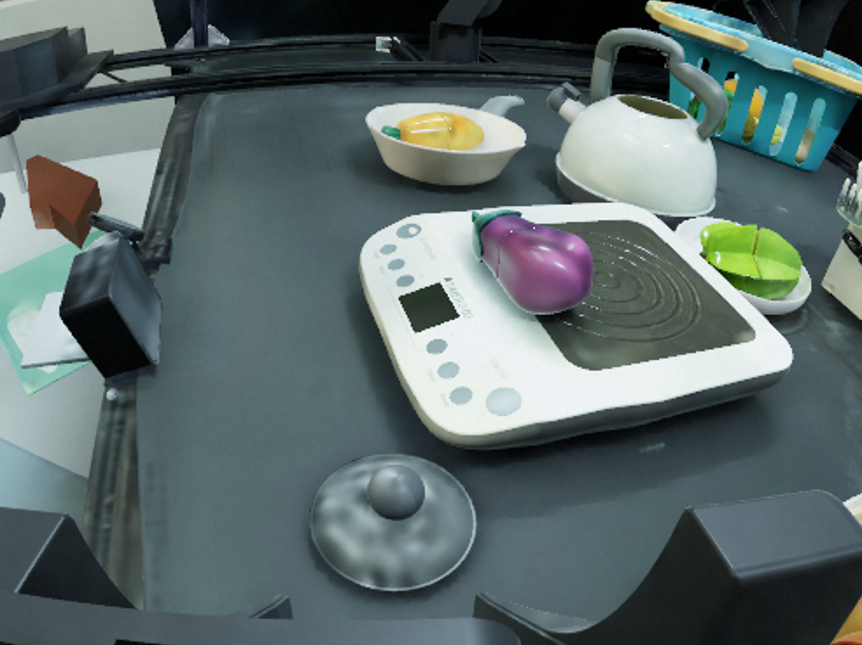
width of the round lid @ (420,518) in scene = 5.9 centimeters
the toy frying pan @ (478,165) compared to the teal basket @ (803,88), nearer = The toy frying pan
